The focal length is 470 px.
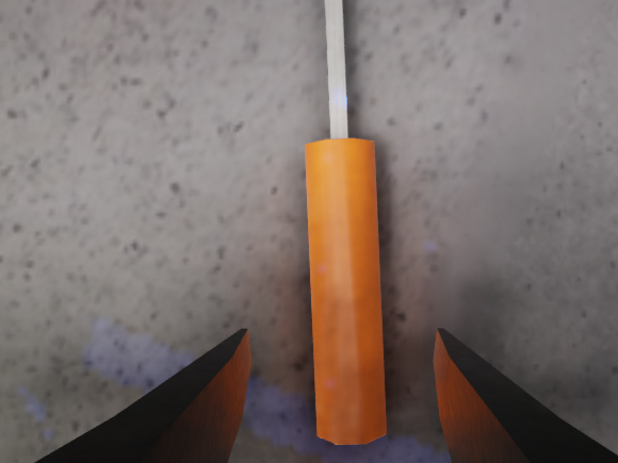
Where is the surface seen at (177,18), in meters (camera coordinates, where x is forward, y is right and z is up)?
(0.148, -0.040, 0.065)

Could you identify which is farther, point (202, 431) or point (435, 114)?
point (435, 114)

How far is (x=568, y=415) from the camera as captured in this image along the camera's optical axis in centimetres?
13.6

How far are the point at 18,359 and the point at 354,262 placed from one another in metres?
0.109

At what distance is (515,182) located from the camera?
0.138m

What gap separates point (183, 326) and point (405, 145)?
87mm

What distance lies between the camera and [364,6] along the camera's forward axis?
143 mm

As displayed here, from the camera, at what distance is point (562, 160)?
13.7 cm

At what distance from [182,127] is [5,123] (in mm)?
55

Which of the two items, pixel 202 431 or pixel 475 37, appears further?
pixel 475 37

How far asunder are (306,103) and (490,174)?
6.0 cm

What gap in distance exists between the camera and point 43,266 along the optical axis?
0.151 m

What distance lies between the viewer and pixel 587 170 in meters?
0.136

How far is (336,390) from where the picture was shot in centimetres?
12.3

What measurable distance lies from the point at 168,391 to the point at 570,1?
0.496 ft

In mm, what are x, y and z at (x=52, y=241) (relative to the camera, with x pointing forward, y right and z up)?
(150, -78, -3)

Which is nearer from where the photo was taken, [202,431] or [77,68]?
[202,431]

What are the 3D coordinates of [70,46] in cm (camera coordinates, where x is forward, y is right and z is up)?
(15.0, -7.3, 5.7)

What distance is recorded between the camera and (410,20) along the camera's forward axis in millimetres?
141

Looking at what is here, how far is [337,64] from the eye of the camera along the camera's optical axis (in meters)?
0.130

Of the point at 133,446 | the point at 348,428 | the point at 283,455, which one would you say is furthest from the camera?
the point at 283,455

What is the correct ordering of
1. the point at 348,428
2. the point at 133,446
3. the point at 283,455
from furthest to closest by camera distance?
the point at 283,455 → the point at 348,428 → the point at 133,446

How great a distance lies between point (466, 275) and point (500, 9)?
0.081 m
